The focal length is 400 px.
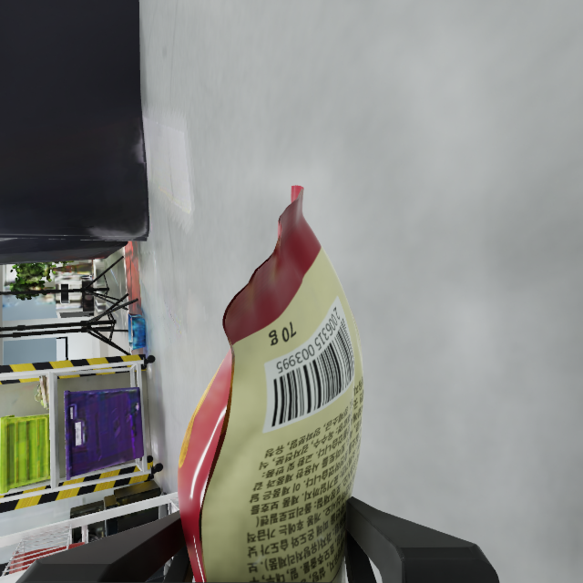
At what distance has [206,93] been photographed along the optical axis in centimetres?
106.8

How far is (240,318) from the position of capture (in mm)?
78

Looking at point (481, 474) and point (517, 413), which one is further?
point (481, 474)

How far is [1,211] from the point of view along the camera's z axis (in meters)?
1.67

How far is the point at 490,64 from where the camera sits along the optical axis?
33.5cm

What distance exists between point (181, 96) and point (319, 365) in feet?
4.66

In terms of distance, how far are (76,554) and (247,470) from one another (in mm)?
43

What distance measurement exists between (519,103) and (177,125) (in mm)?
1295

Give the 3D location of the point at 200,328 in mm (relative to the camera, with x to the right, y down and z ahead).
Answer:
(-272, 111, 1205)

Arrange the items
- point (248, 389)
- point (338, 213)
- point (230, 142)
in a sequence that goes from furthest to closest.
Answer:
point (230, 142) → point (338, 213) → point (248, 389)

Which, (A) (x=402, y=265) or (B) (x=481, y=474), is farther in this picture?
(A) (x=402, y=265)

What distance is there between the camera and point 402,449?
0.45 metres

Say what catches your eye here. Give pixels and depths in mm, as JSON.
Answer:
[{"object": "purple bin", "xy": [116, 441], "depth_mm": 1759}, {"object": "white wire rack", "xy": [19, 537], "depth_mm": 718}]

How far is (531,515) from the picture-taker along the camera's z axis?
31.8cm

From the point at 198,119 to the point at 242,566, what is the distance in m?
1.21

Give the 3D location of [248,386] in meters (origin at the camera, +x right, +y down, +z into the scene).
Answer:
(-0.011, 0.023, 0.098)

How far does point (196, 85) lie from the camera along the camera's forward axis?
115.4cm

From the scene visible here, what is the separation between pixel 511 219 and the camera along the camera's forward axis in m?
0.32
